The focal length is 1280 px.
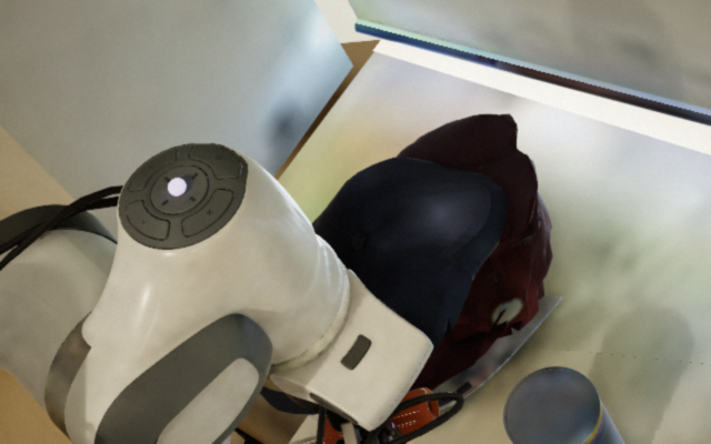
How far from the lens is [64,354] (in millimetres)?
673

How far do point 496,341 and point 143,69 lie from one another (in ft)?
1.309

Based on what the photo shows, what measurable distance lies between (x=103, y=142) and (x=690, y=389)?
21.63 inches

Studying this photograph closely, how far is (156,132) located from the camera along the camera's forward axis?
1.197 meters

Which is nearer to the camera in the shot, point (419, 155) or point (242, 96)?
point (419, 155)

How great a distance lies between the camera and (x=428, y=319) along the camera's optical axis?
0.999 m

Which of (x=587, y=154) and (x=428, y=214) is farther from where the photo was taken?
(x=587, y=154)

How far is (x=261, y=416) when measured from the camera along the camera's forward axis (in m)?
1.685

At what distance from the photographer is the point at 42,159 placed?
110.4cm

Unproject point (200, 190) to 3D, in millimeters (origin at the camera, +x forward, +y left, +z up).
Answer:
(654, 79, 16)

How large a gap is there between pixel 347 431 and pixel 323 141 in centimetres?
55.1

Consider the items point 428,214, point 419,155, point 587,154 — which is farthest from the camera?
point 587,154

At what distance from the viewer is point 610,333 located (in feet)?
3.590

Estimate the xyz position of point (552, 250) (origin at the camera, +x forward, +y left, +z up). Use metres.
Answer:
(1.163, -0.179, -0.026)

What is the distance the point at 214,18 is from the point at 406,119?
231 millimetres

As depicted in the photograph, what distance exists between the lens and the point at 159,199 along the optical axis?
65.7 centimetres

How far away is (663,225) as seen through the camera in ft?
3.712

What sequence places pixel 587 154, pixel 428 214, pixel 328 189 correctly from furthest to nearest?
pixel 328 189 > pixel 587 154 > pixel 428 214

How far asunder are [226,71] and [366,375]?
56.8 centimetres

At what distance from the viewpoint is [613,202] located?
1165mm

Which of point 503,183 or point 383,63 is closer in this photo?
point 503,183

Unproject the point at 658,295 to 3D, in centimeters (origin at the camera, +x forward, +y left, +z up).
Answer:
(109.6, -25.8, -6.3)

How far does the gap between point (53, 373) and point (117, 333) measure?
4.7cm
